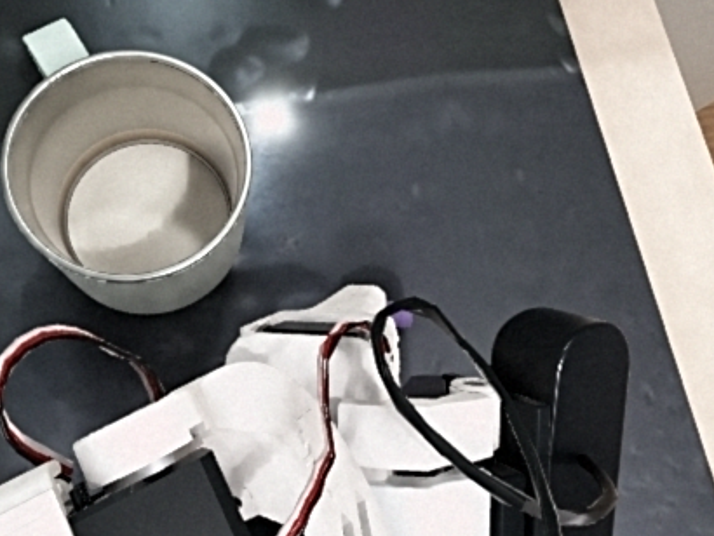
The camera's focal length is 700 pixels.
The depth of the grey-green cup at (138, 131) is 31.6 centimeters.
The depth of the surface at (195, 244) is 32.4 centimeters.
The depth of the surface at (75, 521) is 12.0 centimeters.
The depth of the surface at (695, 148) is 40.3 centimeters.
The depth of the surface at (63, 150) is 28.3 centimeters.
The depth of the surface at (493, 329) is 35.9 centimeters.
